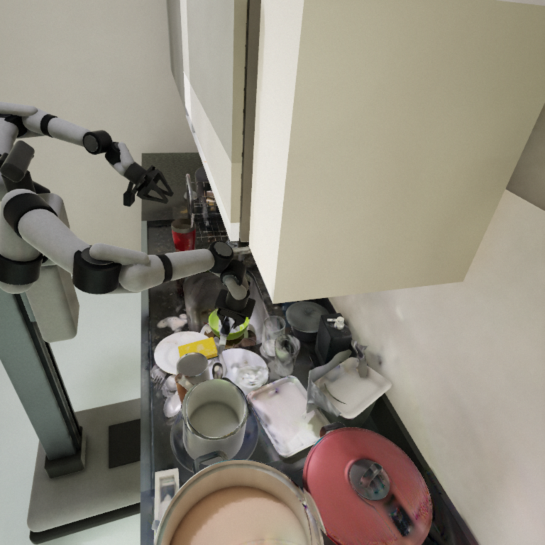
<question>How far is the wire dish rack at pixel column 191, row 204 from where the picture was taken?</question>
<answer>~1.54 metres</answer>
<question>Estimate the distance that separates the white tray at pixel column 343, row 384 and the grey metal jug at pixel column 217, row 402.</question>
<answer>~0.33 metres</answer>
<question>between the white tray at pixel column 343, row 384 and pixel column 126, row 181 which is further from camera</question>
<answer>pixel column 126, row 181</answer>
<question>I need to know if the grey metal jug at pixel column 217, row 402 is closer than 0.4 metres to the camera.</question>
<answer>no</answer>
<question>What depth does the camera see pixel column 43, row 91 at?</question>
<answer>~2.20 metres</answer>
